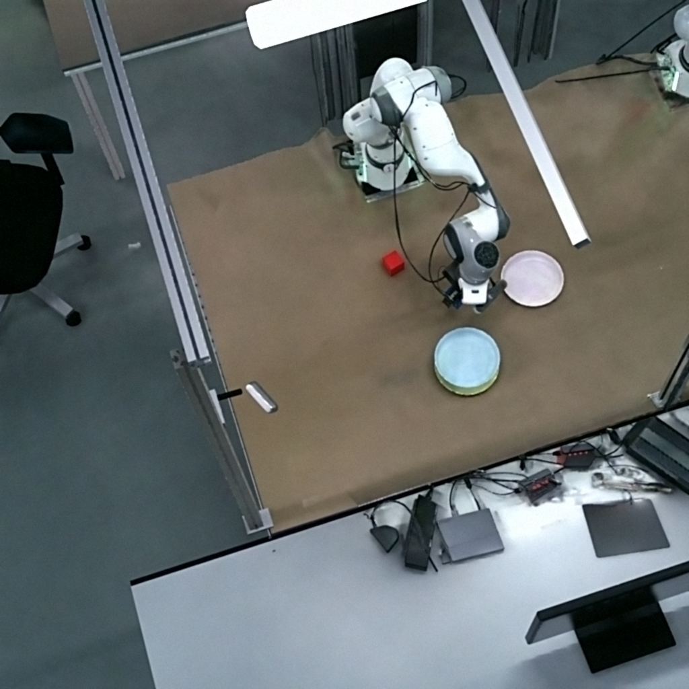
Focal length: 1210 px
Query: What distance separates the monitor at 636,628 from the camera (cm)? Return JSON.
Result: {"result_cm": 322}
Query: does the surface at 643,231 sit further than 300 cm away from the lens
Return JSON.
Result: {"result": true}
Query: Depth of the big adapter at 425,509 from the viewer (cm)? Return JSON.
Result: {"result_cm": 335}
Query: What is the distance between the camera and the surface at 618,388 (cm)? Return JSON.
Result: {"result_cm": 350}
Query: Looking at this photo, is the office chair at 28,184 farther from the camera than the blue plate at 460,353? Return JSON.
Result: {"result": true}
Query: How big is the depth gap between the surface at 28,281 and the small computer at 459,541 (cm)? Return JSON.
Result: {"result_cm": 74}
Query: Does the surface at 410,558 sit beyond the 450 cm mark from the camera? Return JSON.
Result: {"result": false}
